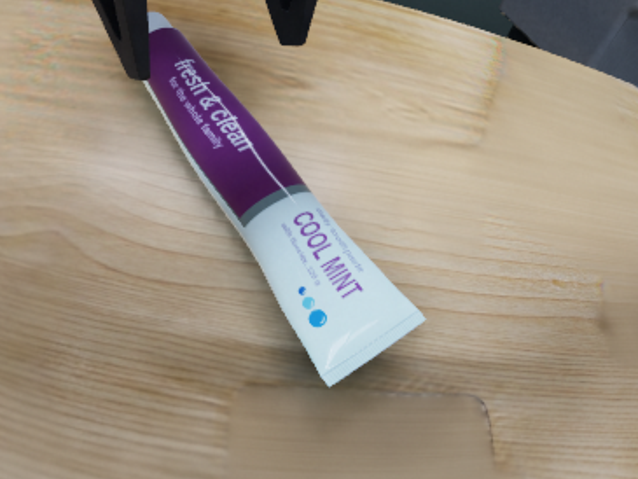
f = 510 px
If I'm looking through this camera, how far away is the spot at x=402, y=331?
(A) 17.8 cm
(B) 38.6 cm
Answer:
(A)
If I'm looking through this camera, how far away is the spot at x=336, y=315?
(A) 11.9 cm
(B) 17.1 cm
Answer:
(B)
If I'm looking through this camera, how far away is the spot at x=572, y=6?
(A) 49.4 cm
(B) 28.7 cm
(C) 85.1 cm
(D) 146.7 cm
Answer:
(A)
